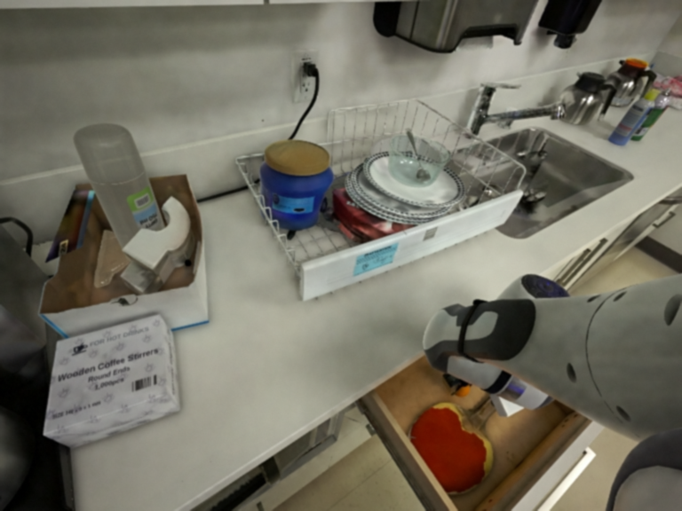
i need the depth for the tall translucent bottle @ [129, 212]
(Unit: cm) No need to be exact.
60 cm
i need the depth for the white box @ [110, 399]
(Unit: cm) No need to be exact.
45 cm
i need the depth for point [676, 290]
(Unit: cm) No need to be exact.
18 cm
